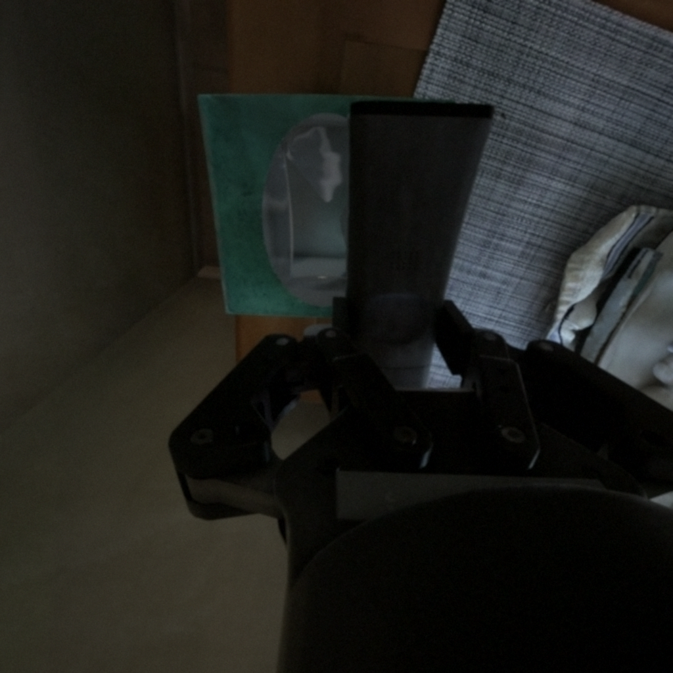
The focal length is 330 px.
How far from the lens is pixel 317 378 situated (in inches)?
5.01

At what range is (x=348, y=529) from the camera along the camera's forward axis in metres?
0.061

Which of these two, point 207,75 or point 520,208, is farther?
point 207,75

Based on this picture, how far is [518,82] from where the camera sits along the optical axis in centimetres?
24.5

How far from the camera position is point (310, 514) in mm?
63

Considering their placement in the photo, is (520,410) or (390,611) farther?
(520,410)

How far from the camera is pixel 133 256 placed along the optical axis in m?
0.614

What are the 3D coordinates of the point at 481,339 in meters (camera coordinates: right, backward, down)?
(0.055, -0.125, 0.001)

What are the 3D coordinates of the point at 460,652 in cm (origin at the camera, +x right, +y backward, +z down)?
(1.1, -2.9, 2.8)

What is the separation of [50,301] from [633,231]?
65.3 centimetres

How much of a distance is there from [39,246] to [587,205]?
60.1cm

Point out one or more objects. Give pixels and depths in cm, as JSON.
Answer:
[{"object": "dark gray remote control", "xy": [384, 289], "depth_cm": 14.7}]

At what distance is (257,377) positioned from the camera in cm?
10.1

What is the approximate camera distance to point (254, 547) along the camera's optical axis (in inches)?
12.51

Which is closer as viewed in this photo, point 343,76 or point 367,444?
point 367,444

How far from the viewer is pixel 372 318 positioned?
0.511 ft

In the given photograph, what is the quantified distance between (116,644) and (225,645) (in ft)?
0.259

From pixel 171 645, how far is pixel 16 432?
319 millimetres
